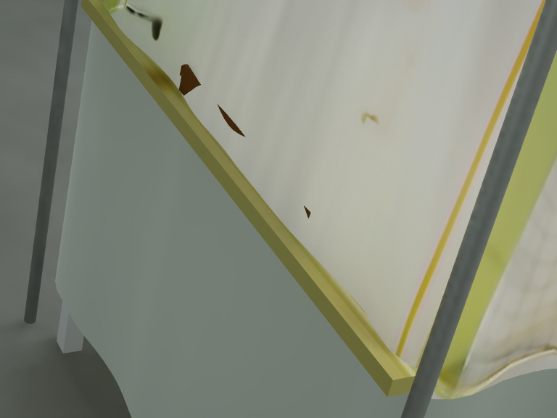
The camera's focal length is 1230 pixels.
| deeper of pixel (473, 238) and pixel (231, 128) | pixel (231, 128) |
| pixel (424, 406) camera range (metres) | 1.3 |
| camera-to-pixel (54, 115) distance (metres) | 2.2 |
